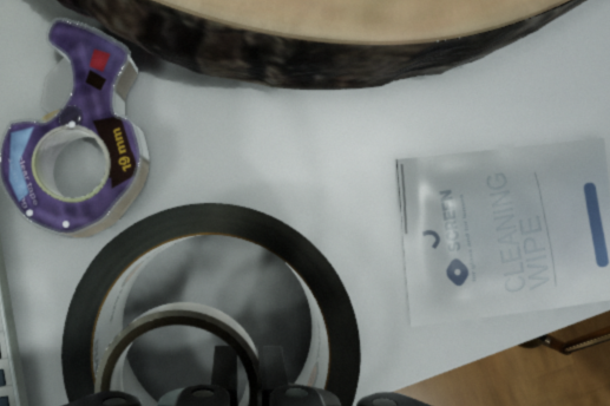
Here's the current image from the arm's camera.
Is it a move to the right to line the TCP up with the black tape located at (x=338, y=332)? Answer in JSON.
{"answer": true}
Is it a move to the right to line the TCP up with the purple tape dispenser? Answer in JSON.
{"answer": false}
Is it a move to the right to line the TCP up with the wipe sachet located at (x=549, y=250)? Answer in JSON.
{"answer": true}
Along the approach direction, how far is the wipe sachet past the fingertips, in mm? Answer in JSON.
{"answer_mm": 66}
